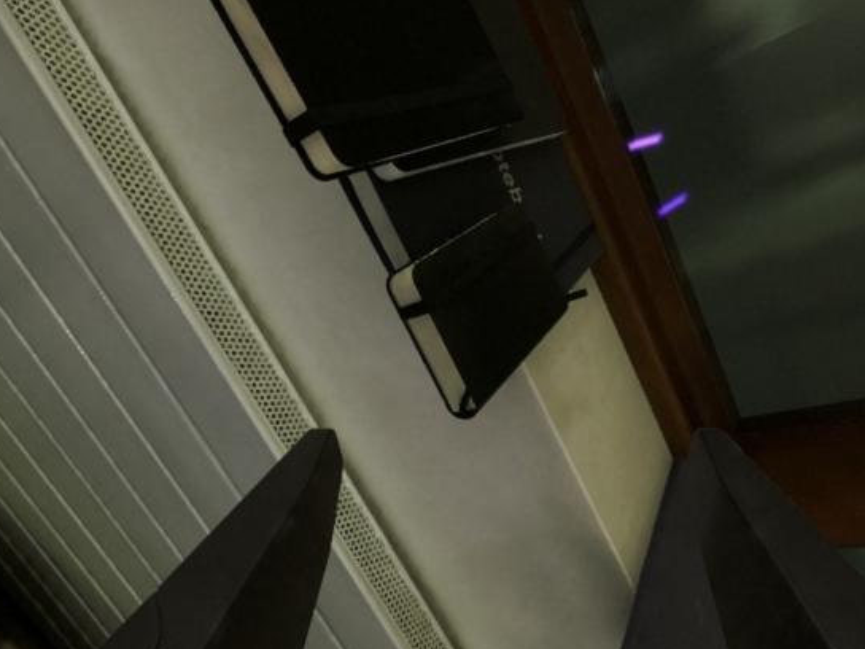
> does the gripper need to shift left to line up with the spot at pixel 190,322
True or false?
true
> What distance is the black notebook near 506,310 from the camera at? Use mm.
277 mm
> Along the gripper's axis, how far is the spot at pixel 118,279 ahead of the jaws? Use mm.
253 mm
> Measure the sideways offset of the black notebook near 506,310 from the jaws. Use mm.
left: 3 mm
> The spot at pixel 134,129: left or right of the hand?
left
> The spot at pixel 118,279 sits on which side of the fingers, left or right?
left
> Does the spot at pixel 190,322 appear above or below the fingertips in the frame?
above
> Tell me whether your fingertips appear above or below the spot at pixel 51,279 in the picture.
below
